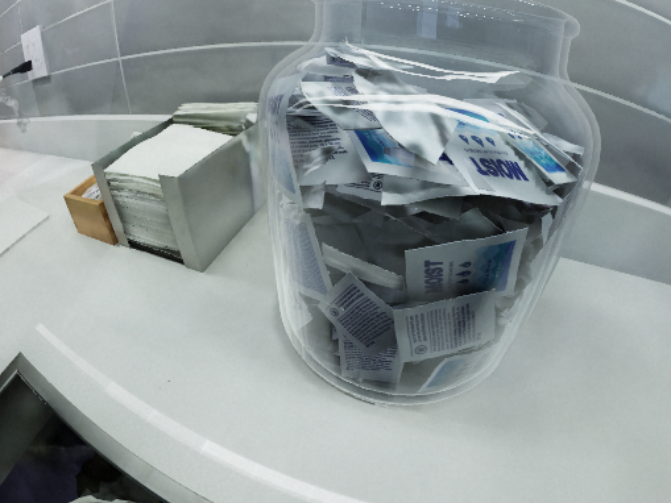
[request] Figure out whether the napkins at (222, 119) or the metal napkin holder at (203, 225) is nearer the camera.
[reply] The metal napkin holder.
[request] What is the true 3D distance from the metal napkin holder at (203, 225) to the napkins at (222, 119) (cm)? Round it. Say it as you would aloud.
[reply] Fourteen centimetres.
[request] From where this photo was taken, how far away is pixel (21, 370) (cm)? Round it. Say it as you would aloud.
[reply] Twenty-two centimetres.
[request] Depth of pixel (165, 161) from the viewer (cm)? Round it. Say it as you would aloud.
[reply] Thirty-one centimetres.
[request] Tell me: pixel (224, 340) or pixel (8, 253), which is nearer the camera?
[reply] Pixel (224, 340).
[request] Nearer to camera: pixel (645, 163), or pixel (202, 427)?
[reply] Pixel (202, 427).
[request] Please tell me the depth of pixel (632, 379) as seen from the camera. (Unit: cm) Round it. Say it as you would aloud.
[reply] Twenty-three centimetres.
